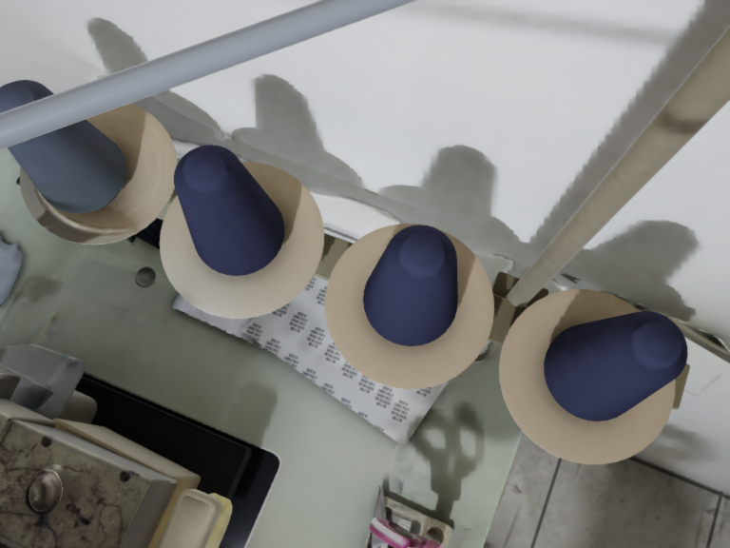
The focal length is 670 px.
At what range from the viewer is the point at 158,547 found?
1.930 feet

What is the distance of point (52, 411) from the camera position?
26.37 inches

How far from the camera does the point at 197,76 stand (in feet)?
0.412

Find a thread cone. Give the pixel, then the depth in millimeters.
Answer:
[583,383], 436 millimeters

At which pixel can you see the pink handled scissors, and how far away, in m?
[385, 527], 0.588 m

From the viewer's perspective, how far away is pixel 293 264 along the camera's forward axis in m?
0.530

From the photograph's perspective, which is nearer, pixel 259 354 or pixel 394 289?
pixel 394 289

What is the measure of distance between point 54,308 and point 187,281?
0.351 meters

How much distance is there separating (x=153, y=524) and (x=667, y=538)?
1.194m

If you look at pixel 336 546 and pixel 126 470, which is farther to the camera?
pixel 336 546

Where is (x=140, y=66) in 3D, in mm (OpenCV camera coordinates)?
(-42, -38, 123)

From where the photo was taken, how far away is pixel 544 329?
1.688ft

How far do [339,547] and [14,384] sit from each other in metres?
0.370

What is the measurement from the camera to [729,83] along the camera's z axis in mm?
226

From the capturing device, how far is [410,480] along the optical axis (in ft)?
2.414

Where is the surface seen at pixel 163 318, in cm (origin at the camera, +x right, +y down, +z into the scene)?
(-23.9, 5.2, 78.7)

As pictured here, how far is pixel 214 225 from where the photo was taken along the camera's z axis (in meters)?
0.435

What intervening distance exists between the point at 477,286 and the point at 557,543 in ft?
3.541
